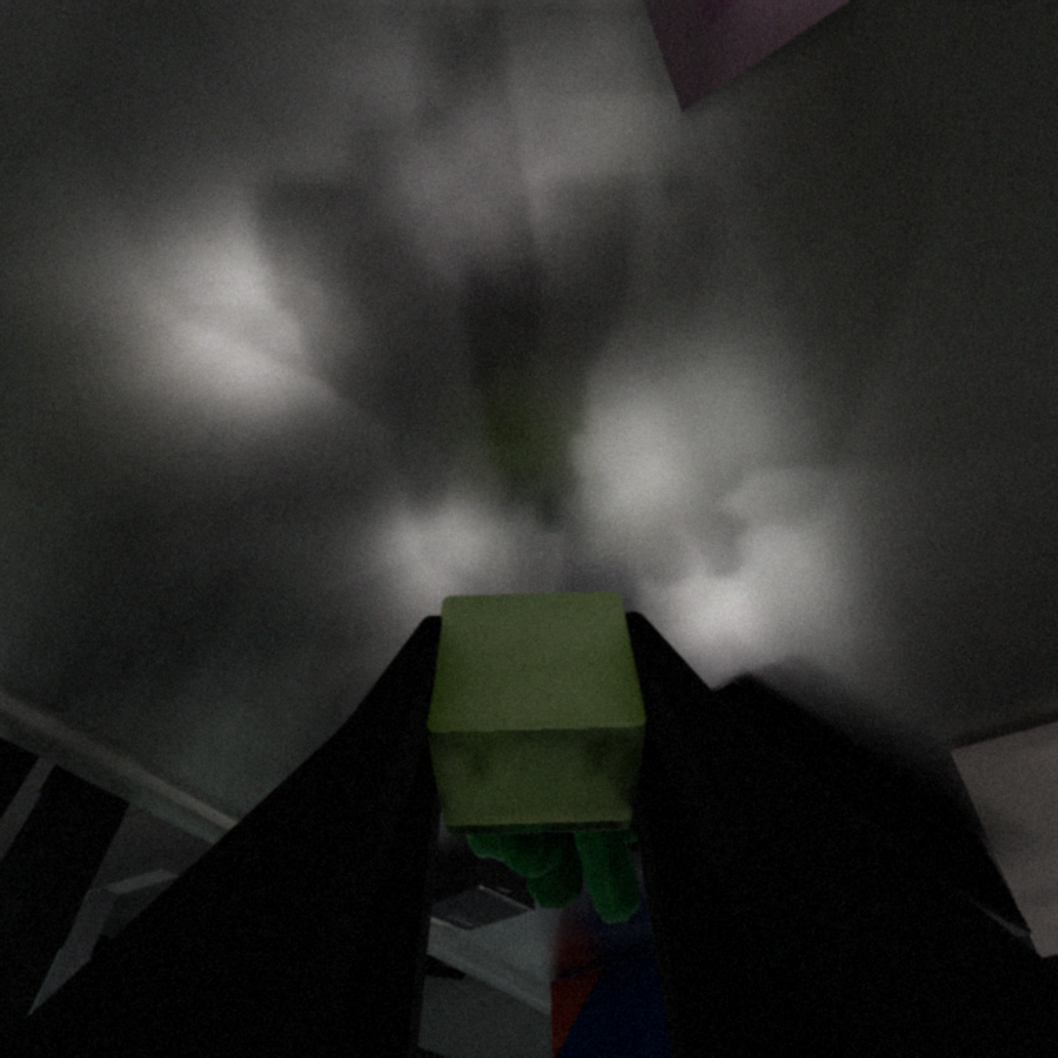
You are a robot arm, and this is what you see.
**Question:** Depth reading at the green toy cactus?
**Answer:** 90 millimeters.

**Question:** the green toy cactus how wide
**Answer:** Somewhere near 30 millimeters.

